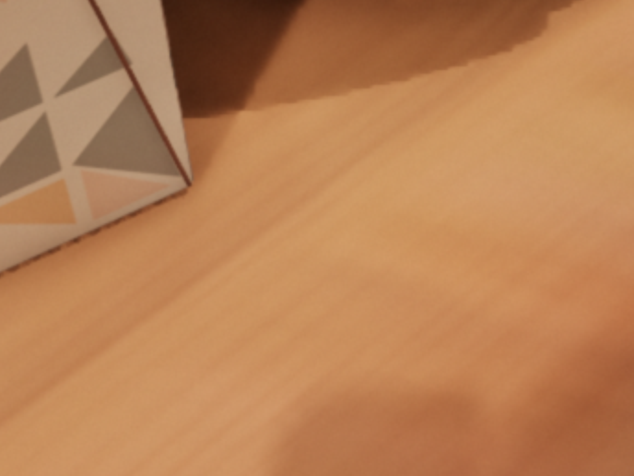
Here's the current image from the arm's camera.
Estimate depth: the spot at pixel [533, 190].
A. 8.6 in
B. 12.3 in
B. 12.3 in

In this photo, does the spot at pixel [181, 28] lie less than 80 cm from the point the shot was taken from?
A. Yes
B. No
A. Yes

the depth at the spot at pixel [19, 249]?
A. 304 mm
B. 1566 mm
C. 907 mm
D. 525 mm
A. 304 mm

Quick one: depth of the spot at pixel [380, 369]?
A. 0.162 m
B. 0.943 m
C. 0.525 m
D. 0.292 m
D. 0.292 m

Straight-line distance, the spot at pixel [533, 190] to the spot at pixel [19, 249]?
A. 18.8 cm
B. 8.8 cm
B. 8.8 cm

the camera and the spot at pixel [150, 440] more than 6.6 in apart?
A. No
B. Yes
B. Yes

